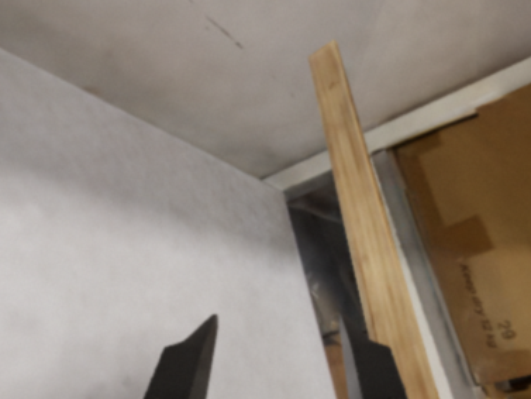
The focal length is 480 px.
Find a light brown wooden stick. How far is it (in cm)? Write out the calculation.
Position in the image: (352, 192)
Edges: (349, 245), (391, 233)
Span in pixels = √((391 - 349)² + (245 - 233)²) = 44 px
Physical span ≈ 3.2 cm
Distance from the camera = focal length × physical span / span in pixels = 480 × 3.2 / 44 = 34.9 cm
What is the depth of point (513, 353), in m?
0.674
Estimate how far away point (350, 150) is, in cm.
39.1
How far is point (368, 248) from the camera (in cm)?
33.8
